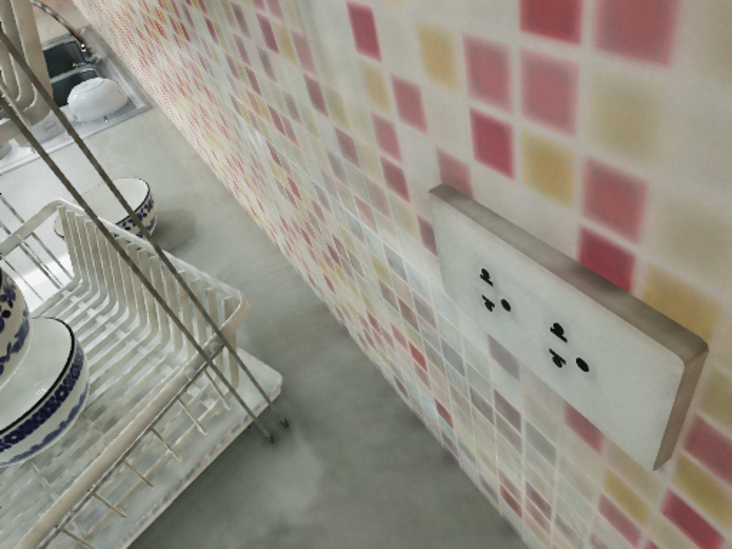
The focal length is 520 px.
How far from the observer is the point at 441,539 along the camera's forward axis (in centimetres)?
42.1

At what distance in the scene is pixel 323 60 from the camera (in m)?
0.268

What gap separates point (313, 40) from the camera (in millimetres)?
267

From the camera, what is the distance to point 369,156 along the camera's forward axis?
280mm

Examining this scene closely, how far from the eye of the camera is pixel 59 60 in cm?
202.7

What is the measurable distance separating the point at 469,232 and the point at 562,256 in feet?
0.136

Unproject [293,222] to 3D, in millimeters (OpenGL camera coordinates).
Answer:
(-77, 55, -557)

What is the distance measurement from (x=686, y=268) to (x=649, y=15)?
64 millimetres

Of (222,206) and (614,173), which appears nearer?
(614,173)

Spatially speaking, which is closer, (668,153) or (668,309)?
(668,153)

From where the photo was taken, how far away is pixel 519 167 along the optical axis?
175mm

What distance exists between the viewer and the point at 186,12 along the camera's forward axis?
0.492m

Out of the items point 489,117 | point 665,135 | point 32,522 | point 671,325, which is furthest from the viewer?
point 32,522

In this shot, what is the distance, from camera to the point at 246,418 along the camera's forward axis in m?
0.503

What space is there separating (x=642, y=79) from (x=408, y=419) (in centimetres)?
42.8

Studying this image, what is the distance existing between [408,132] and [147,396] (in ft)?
1.368

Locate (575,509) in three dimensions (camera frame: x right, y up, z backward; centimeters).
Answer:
(11.4, -12.8, -28.6)
